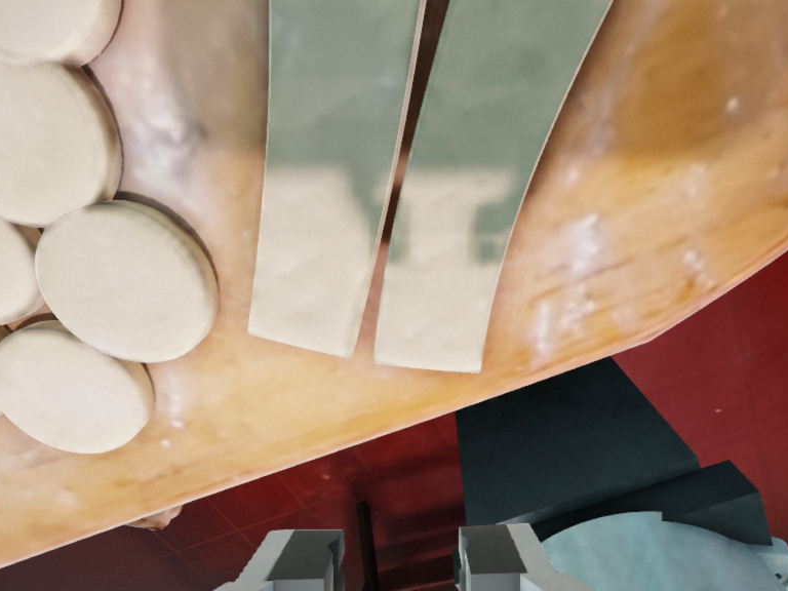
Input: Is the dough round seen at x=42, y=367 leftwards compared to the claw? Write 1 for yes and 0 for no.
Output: 1
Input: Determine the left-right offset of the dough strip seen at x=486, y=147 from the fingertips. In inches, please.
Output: My estimate is 1.1 inches right.
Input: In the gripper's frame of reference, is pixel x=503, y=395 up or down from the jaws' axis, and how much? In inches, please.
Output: Move 0.7 inches down.
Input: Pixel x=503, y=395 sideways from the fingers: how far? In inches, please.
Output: For pixel x=503, y=395: 3.2 inches right.
